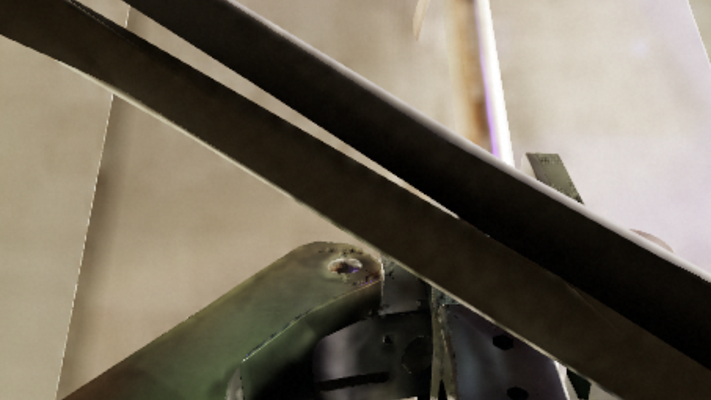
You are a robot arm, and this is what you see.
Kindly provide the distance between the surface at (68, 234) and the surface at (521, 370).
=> Around 0.25 meters, point to point.
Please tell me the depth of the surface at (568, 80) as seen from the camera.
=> Estimated at 0.23 meters.
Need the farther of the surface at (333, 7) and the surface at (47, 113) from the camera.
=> The surface at (47, 113), by depth.
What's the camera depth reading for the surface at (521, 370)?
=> The camera is 0.09 meters from the surface at (521, 370).
